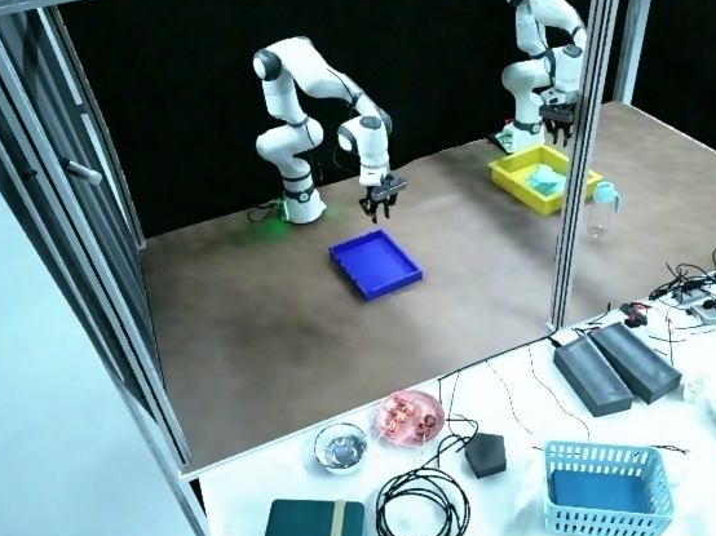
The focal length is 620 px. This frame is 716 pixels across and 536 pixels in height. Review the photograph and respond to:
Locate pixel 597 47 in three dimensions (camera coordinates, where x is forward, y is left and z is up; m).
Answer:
(1.362, -0.527, 0.486)

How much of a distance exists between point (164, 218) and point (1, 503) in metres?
1.312

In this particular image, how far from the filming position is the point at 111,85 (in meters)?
2.157

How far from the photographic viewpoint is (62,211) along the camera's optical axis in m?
1.179

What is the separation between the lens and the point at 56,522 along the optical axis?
237.7 cm

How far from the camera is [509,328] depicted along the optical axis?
1.948m

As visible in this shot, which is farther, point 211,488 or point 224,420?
point 224,420

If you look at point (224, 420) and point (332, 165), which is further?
point (332, 165)

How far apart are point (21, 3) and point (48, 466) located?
2.205m

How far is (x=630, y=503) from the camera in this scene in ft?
4.622

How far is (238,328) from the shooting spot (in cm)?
207.0

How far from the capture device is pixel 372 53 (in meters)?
2.457

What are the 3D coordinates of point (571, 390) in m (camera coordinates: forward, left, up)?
(1.749, -0.608, -0.349)

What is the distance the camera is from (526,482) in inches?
60.82

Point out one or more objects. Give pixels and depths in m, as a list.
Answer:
- blue container (357,258): 2.292 m
- round bowl (340,455): 1.656 m
- blue basket (666,521): 1.306 m
- dark grey box (641,363): 1.727 m

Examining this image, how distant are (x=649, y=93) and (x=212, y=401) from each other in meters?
2.472

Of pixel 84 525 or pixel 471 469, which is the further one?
pixel 84 525

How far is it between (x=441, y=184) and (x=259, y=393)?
126.5cm
